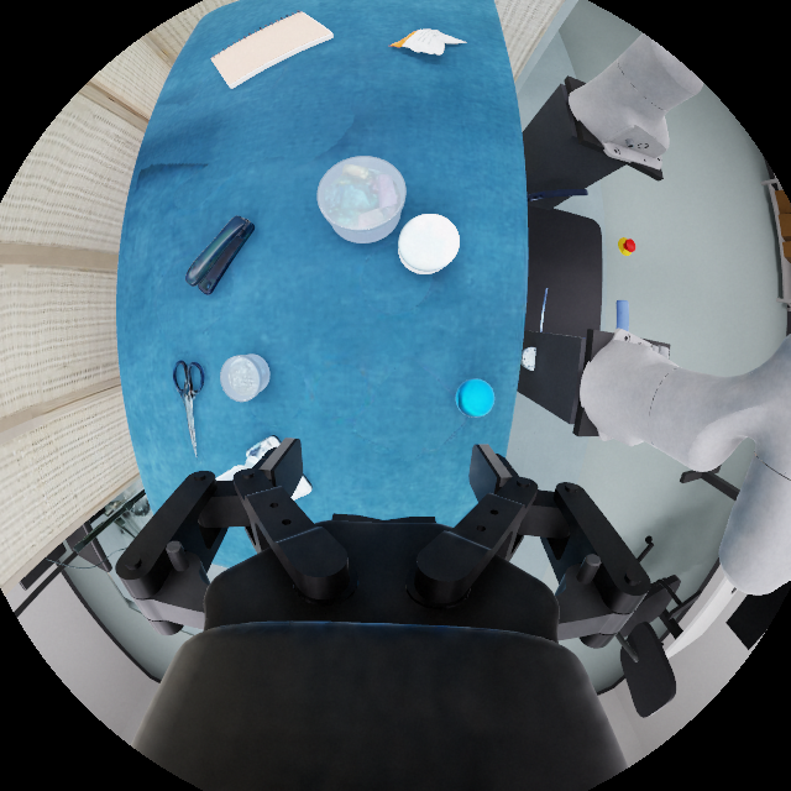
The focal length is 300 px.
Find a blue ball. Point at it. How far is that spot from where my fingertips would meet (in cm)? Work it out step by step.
Where the fingertips would meet: at (386, 455), depth ≈ 15.2 cm
Blue ball: at (471, 394), depth ≈ 36.8 cm
Ahead = object depth − fingertip depth = 36.8 − 15.2 = 21.6 cm
Right of the fingertips ≈ 9.9 cm
Down from the fingertips ≈ -3.1 cm
Distance = √(ahead² + right² + down²) = √(21.6² + 9.9² + (-3.1)²) = 24.0 cm
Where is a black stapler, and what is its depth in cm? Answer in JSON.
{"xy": [226, 245], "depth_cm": 32.8}
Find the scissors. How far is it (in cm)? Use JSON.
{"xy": [192, 431], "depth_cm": 42.1}
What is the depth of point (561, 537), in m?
0.094
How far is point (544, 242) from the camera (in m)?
0.902
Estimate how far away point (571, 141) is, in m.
0.330
